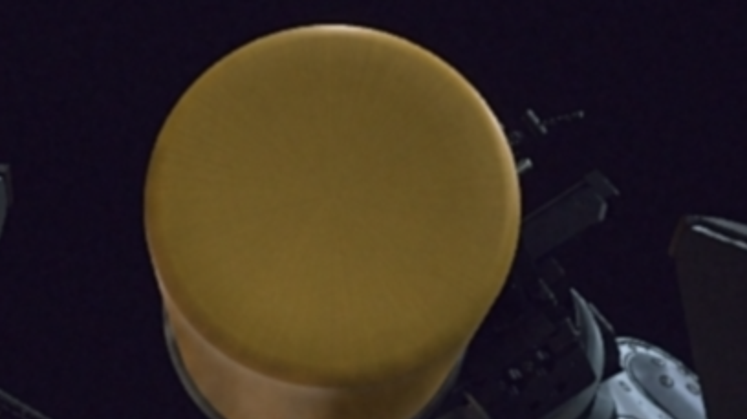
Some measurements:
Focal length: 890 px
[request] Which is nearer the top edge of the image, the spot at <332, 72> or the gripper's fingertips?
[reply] the spot at <332, 72>
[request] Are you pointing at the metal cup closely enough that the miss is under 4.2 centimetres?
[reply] yes
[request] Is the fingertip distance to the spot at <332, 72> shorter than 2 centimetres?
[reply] no
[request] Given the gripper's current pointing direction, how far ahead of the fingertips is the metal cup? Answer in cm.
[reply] 1.8
